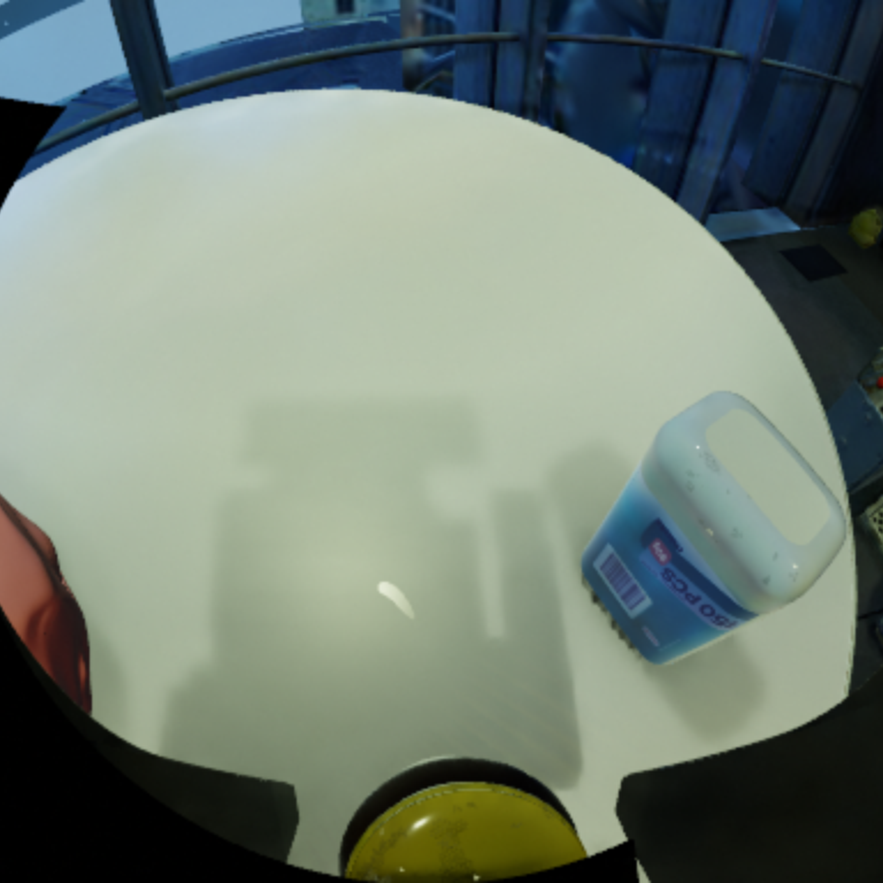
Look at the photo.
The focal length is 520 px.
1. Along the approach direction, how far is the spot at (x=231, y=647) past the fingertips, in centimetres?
The spot at (x=231, y=647) lies ahead of the gripper tips, along the gripper axis, by 8.8 centimetres.
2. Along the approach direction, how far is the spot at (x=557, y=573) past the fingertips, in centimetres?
The spot at (x=557, y=573) lies ahead of the gripper tips, along the gripper axis, by 10.7 centimetres.
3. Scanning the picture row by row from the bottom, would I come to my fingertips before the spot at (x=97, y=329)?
Yes.
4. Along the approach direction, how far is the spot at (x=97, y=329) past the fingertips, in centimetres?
The spot at (x=97, y=329) lies ahead of the gripper tips, along the gripper axis, by 19.9 centimetres.
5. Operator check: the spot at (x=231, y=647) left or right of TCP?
The spot at (x=231, y=647) is positioned to the gripper's left.
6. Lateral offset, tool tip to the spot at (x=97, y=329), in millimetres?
The lateral shift required before the jaws line up with the spot at (x=97, y=329) is 221 millimetres to the left.
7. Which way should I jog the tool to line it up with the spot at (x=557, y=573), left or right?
Aligning the TCP with the spot at (x=557, y=573) requires a shift to the right.
